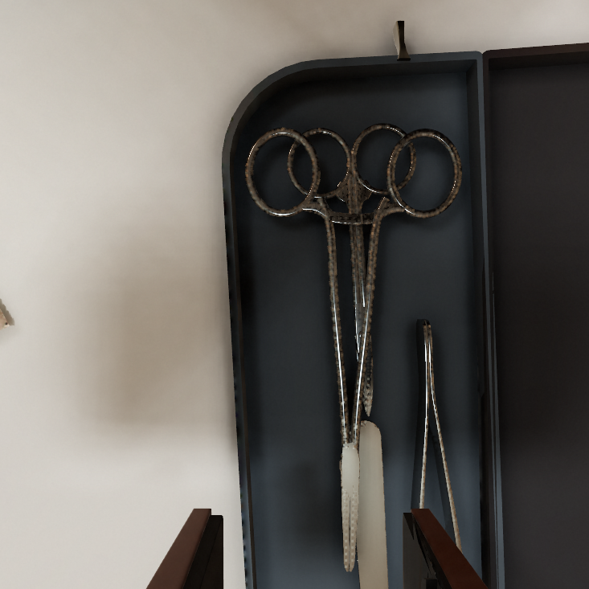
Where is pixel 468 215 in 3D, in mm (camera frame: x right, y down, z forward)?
(65, -29, 150)

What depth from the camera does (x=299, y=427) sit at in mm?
153

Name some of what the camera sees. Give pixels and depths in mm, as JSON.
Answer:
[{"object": "long steel clamp", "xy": [346, 456], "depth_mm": 147}, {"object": "scissors", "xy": [357, 186], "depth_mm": 147}, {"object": "steel tweezers", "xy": [425, 369], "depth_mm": 143}]

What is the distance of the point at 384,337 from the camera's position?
0.152 metres

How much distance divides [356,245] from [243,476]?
94mm

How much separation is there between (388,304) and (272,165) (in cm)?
6.8

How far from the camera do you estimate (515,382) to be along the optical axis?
0.152 meters

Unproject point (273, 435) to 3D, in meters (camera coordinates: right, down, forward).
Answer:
(-0.008, 0.054, 0.153)

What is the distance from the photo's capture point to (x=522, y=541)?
0.154 m

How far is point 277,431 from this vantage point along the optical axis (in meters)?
0.153

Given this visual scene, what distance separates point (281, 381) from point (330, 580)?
0.081 meters

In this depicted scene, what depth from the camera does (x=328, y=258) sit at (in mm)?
146

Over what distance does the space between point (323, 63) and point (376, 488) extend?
15.5 centimetres

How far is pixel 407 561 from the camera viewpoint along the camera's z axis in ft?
0.291

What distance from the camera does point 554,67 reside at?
0.481ft
